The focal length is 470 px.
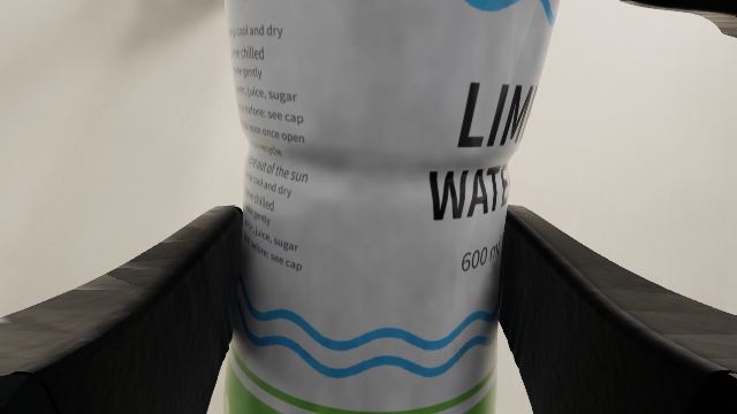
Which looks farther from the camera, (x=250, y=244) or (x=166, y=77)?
(x=166, y=77)

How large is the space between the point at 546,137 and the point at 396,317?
0.30 metres

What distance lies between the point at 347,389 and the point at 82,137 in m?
0.27

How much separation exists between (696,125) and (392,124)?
41.3cm

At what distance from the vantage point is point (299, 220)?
0.281 ft

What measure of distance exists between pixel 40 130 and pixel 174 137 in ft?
0.25

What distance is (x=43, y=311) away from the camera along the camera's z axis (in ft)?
0.21

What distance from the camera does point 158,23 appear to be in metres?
0.33

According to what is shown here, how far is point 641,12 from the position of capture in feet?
1.41

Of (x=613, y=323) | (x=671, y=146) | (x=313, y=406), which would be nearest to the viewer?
(x=613, y=323)

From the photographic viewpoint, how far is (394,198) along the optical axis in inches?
3.20

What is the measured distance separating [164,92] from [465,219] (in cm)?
27.7

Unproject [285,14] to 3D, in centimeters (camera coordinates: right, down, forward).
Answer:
(-1.3, -3.0, 7.4)

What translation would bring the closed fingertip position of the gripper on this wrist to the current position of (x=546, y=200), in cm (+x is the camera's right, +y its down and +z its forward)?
(12.5, -1.2, 21.7)

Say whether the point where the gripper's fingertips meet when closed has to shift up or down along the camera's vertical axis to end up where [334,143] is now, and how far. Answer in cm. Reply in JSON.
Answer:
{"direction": "up", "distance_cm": 1.9}

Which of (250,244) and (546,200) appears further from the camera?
(546,200)

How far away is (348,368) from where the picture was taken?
0.09 meters

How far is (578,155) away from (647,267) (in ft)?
0.30

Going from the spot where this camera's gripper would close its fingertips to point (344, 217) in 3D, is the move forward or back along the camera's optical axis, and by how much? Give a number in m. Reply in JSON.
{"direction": "back", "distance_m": 0.032}

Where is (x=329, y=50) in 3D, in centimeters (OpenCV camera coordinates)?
(-0.6, -2.4, 7.3)

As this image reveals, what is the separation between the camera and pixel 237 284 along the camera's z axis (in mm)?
107

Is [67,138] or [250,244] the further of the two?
[67,138]

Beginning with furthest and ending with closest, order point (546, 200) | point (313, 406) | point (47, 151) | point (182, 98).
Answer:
point (546, 200)
point (182, 98)
point (47, 151)
point (313, 406)

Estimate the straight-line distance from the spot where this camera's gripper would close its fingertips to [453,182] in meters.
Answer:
0.04

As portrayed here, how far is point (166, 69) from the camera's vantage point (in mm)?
313

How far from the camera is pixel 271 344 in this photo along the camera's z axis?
9.4 centimetres

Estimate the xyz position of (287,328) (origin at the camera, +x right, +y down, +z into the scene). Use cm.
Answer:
(-1.6, 2.3, 9.1)
